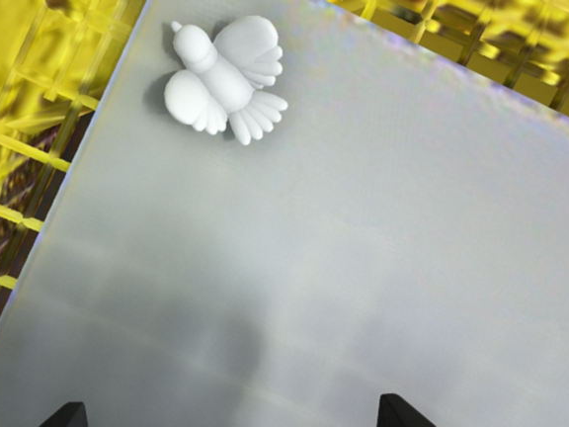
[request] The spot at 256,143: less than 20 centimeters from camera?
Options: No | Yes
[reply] Yes
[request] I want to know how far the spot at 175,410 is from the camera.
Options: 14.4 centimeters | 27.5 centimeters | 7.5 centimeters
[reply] 14.4 centimeters
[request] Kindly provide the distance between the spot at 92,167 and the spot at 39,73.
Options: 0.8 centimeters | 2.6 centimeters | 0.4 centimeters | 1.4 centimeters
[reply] 2.6 centimeters
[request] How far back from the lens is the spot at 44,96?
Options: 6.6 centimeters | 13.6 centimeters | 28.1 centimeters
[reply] 13.6 centimeters
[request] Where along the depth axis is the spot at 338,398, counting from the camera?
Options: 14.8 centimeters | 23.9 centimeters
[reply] 14.8 centimeters
